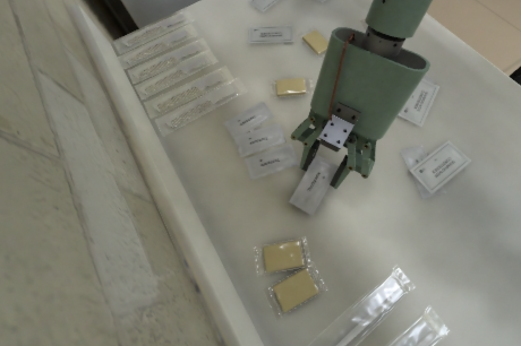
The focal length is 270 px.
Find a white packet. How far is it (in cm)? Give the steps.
Position in the image: (309, 199)
Edge pixels: (300, 209), (328, 160)
Size in pixels = √((328 − 300)² + (209 − 160)²) = 56 px
Physical size ≈ 8.3 cm
Distance = focal length × physical size ÷ size in pixels = 270 × 8.3 ÷ 56 = 40.0 cm
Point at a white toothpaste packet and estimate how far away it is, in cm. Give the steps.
Position in the image: (284, 159)
Edge pixels: (248, 169), (295, 154)
Size in pixels = √((295 − 248)² + (169 − 154)²) = 49 px
Physical size ≈ 8.2 cm
Distance = focal length × physical size ÷ size in pixels = 270 × 8.2 ÷ 49 = 45.2 cm
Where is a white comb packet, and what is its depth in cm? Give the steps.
Position in the image: (186, 34)
Edge pixels: (121, 63), (194, 28)
Size in pixels = √((194 − 121)² + (63 − 28)²) = 81 px
Physical size ≈ 16.4 cm
Distance = focal length × physical size ÷ size in pixels = 270 × 16.4 ÷ 81 = 54.7 cm
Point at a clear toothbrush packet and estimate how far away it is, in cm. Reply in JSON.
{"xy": [416, 344], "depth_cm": 33.2}
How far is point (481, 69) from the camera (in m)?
0.501
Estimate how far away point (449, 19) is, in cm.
167.5
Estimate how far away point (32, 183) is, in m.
0.150
